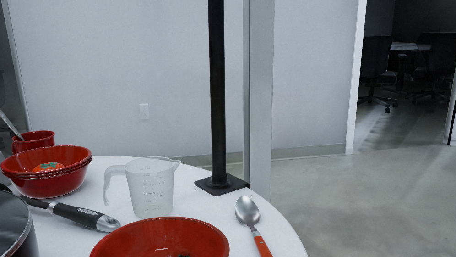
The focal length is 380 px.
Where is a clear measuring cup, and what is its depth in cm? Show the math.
Location: (151, 191)
Opposite edges: (134, 213), (144, 157)
Size in pixels = √((144 - 134)² + (213 - 157)²) = 57 px
Real size ≈ 10.0 cm
Depth = focal length · real size / size in pixels = 380 · 10.0 / 57 = 66.7 cm
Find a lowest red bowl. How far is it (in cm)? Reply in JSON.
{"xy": [64, 183], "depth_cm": 70.5}
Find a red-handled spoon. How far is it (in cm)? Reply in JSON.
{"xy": [251, 214], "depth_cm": 63.3}
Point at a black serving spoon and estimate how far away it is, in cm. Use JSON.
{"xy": [93, 218], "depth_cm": 59.7}
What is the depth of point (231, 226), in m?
0.610
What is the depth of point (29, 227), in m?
0.371
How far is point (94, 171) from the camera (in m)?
0.854
